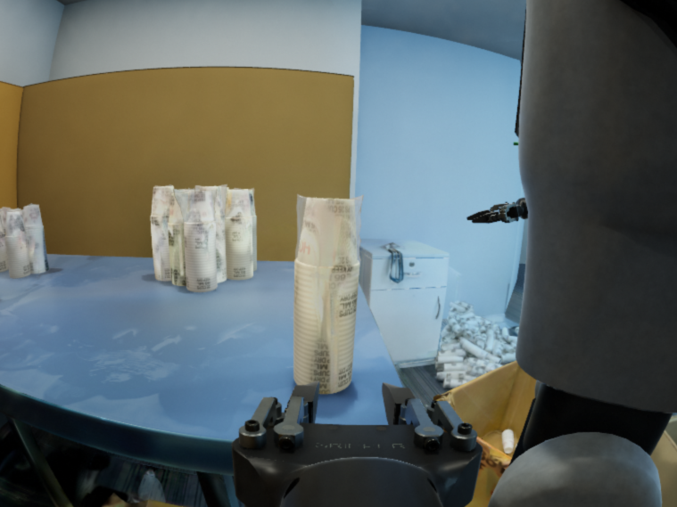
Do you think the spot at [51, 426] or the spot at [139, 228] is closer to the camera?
The spot at [51, 426]
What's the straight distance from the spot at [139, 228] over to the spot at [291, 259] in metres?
0.81 m
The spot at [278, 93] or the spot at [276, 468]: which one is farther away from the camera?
The spot at [278, 93]
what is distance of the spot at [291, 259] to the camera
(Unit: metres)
1.74 m
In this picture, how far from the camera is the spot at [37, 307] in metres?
0.39 m
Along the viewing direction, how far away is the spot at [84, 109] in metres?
1.28 m
